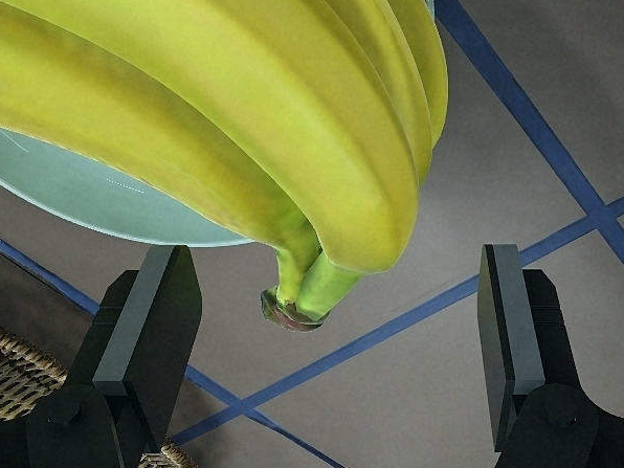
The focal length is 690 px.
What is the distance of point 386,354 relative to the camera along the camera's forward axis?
0.388m

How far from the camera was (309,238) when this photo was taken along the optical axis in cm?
22.5

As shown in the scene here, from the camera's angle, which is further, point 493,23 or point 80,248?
point 80,248

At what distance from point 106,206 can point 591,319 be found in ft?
0.810

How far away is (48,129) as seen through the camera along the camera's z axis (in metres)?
0.196

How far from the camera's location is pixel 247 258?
0.351m

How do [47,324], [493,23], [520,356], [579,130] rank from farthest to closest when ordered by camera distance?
1. [47,324]
2. [579,130]
3. [493,23]
4. [520,356]

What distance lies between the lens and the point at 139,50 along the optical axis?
15.4 centimetres

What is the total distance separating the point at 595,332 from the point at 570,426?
28.2cm

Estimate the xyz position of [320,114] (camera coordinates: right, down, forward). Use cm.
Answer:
(0.2, -2.6, 15.3)

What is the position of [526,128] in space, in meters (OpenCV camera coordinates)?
(0.091, -0.045, 0.287)

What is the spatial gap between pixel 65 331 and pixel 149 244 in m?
0.087

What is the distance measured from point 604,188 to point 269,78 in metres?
0.209

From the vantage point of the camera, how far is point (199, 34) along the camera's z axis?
0.147 m

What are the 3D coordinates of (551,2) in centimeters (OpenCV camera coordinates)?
(9.0, -8.7, 25.2)

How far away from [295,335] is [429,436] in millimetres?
120

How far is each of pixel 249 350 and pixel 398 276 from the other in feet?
0.329

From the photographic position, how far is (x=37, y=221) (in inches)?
13.73

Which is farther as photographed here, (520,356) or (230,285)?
(230,285)

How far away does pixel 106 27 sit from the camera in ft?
0.503

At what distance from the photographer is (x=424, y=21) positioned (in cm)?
21.1

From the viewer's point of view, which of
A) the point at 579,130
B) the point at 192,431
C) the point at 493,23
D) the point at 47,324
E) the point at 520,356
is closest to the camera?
the point at 520,356

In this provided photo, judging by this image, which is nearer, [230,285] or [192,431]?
[230,285]
